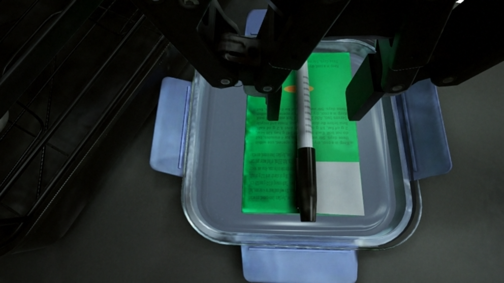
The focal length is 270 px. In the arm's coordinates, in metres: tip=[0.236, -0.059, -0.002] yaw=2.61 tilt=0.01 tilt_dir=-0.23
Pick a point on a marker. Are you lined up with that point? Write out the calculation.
Marker: pixel (300, 81)
Where the gripper would land: (305, 123)
Offset right in the image ≈ -0.001 m
Offset up in the image ≈ 0.034 m
Image right, in the arm's axes = (cos(yaw), sin(yaw)) = (cos(2.61), sin(2.61)) = (-0.862, 0.507)
Image up, in the arm's axes = (-sin(yaw), cos(yaw)) = (-0.507, -0.862)
Move = offset right × image right + offset up × image up = -0.001 × (-0.862, 0.507) + 0.034 × (-0.507, -0.862) = (-0.016, -0.030) m
Goal = tip + move = (0.236, -0.059) + (-0.016, -0.030) = (0.220, -0.089) m
Distance to move = √((-0.016)² + (-0.030)²) = 0.034 m
Lined up (within 0.02 m)? 0.034 ≥ 0.02, so no
